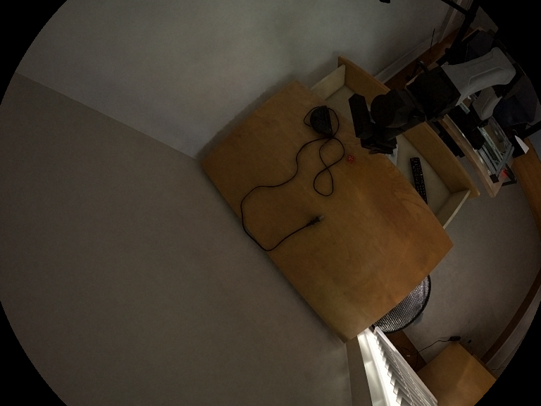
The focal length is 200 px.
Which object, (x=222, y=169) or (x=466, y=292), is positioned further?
(x=466, y=292)

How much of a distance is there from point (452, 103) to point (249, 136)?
59.2 centimetres

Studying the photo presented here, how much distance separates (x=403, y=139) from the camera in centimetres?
70.0

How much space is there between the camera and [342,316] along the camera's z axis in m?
0.510

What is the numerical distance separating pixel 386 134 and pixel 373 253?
1.105 ft

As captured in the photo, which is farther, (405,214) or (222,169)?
(222,169)

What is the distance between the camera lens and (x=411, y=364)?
95.1 centimetres

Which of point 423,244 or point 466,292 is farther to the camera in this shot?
point 466,292

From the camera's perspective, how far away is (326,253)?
21.56 inches

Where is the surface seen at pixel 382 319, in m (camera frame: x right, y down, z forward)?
(0.519, 0.541, 0.707)

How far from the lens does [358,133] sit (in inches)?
12.93

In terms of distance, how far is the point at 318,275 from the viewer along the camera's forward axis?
54.6cm

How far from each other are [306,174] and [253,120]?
0.901 ft

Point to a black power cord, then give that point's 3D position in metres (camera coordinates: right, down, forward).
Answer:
(309, 223), at (0.110, 0.058, 0.546)

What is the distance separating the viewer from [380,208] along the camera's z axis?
51.9 cm

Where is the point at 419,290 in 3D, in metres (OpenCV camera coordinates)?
(0.722, 0.425, 0.703)

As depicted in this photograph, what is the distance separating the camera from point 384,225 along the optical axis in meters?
0.511

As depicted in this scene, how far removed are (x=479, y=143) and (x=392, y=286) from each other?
0.629 metres
